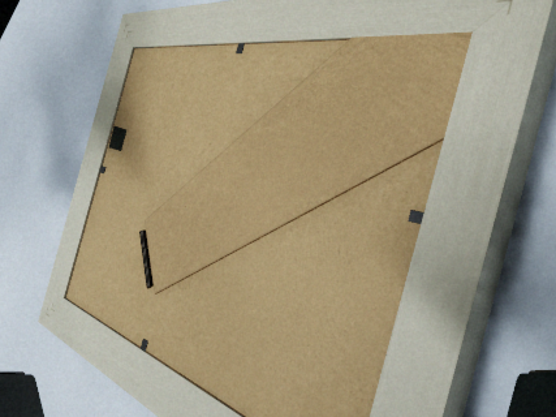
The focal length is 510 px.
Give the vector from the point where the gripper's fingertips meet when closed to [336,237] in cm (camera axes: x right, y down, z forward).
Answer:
(2.2, -1.7, 9.7)

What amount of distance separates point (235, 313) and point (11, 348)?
23.7cm

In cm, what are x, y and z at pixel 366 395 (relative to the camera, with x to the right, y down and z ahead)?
(2.9, 6.1, 16.9)

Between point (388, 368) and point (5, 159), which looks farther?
point (5, 159)

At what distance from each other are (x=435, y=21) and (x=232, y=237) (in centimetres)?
11.4

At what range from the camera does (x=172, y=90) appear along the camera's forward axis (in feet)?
0.88

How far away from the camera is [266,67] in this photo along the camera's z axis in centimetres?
22.7

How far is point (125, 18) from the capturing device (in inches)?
12.22

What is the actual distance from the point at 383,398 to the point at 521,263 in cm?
6.0

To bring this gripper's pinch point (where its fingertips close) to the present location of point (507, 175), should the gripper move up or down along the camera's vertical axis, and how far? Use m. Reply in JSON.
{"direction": "up", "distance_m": 0.037}

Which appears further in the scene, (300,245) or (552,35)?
(300,245)

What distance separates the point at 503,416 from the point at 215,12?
0.21 meters

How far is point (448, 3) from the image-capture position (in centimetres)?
17.5

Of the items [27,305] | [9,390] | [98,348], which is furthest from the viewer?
[27,305]

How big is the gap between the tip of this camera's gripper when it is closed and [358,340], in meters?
0.09

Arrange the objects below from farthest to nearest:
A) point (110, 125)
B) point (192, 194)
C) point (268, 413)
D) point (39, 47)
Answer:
point (39, 47) → point (110, 125) → point (192, 194) → point (268, 413)

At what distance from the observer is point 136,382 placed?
0.24 metres

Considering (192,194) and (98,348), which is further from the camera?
(98,348)

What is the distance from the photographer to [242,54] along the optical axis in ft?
0.78

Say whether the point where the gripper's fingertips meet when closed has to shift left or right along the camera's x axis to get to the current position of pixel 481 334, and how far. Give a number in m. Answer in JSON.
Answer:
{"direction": "right", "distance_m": 0.064}

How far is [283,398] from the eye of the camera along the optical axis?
189 mm

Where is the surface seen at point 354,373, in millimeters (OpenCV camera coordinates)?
(26, 55, 173)

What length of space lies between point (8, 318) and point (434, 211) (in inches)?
13.17

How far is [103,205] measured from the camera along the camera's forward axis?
0.29 metres

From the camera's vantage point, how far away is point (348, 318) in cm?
17.8

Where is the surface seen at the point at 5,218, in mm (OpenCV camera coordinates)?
(-219, 8, 409)

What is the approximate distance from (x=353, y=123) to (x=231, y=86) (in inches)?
2.93
